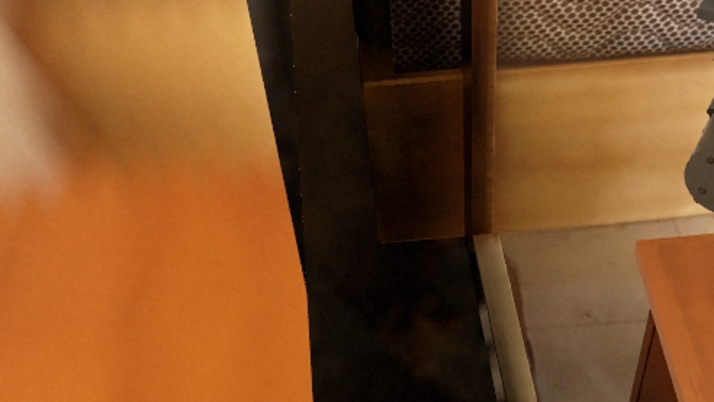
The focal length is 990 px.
Prompt: is the spot at 353,86 nearer to camera compared to the spot at 337,367
True or false?
Response: false

Prompt: Which has more distance from the camera: the spot at 344,50 or the spot at 314,277?
Response: the spot at 344,50

Prompt: How far away does the spot at 353,121 sit from the point where this was shot? [m]
Response: 1.88m

Prompt: How far away from the viewer does the spot at 711,334 sit? [m]
Response: 0.71m

Prompt: Please tell me the depth of the spot at 427,314 as seen from the camera. [m]
Response: 1.57m

